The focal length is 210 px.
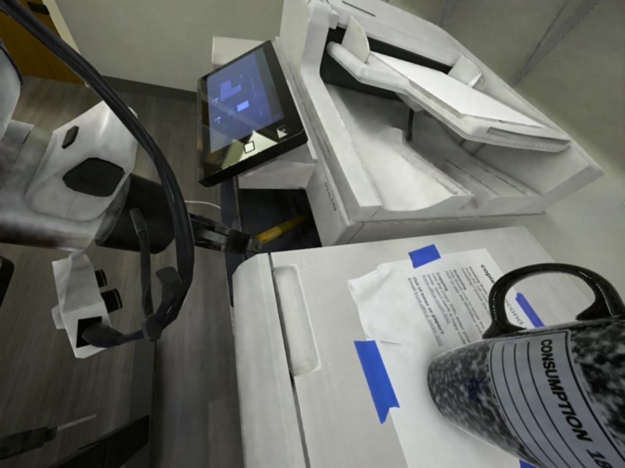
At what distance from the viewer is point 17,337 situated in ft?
2.673

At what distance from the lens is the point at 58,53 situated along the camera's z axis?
85 mm

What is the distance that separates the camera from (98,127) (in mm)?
136

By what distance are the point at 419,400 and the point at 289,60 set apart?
0.598 metres

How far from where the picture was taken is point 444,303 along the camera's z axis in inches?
10.58

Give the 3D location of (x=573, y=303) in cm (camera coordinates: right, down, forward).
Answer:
(43.9, 11.7, 35.1)

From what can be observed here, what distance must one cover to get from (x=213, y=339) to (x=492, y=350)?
3.693 ft

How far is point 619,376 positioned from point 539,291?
0.332 metres

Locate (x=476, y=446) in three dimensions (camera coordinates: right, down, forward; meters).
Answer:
(0.153, 0.199, 0.194)

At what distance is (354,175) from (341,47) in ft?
0.871

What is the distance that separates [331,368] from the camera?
0.193 meters

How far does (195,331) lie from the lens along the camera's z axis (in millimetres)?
998

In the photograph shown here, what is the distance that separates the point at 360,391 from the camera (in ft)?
0.624

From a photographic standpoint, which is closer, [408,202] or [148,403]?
[408,202]

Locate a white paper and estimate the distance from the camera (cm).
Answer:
(439, 87), 33.3 cm

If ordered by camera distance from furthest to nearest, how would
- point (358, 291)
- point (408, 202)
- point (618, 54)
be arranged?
1. point (618, 54)
2. point (408, 202)
3. point (358, 291)

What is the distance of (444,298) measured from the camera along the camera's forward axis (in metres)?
0.274

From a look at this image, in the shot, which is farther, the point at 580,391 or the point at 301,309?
the point at 301,309
